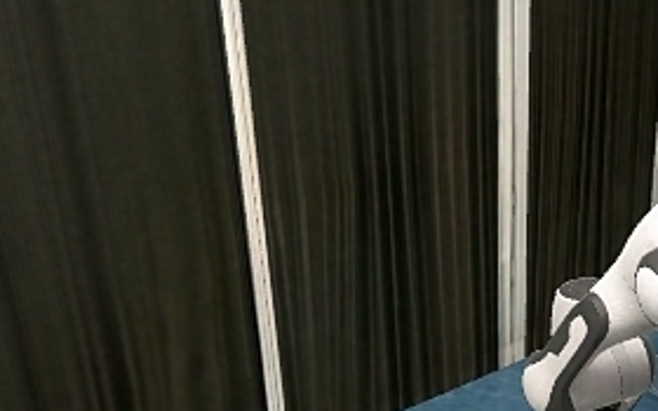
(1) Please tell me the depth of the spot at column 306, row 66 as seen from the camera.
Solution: 7.2 feet.
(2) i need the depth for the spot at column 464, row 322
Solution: 8.6 feet.
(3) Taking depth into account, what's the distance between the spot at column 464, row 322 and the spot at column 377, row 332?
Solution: 0.6 feet.
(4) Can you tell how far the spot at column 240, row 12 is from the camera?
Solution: 6.8 feet.
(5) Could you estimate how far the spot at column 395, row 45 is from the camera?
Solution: 7.4 feet.
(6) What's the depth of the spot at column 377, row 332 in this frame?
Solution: 8.2 feet.
